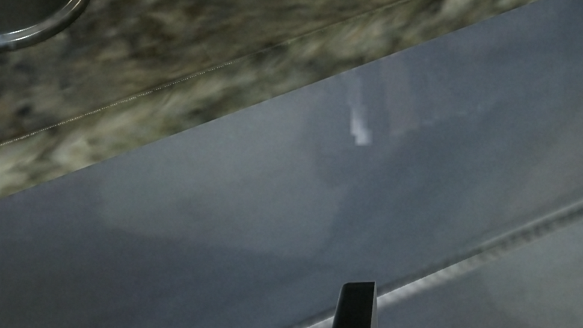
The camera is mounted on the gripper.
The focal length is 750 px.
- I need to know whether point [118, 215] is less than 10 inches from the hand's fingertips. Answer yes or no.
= Yes.
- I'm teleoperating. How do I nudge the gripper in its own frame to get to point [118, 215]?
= Left: 5.2 inches / down: 0.4 inches / forward: 2.9 inches.
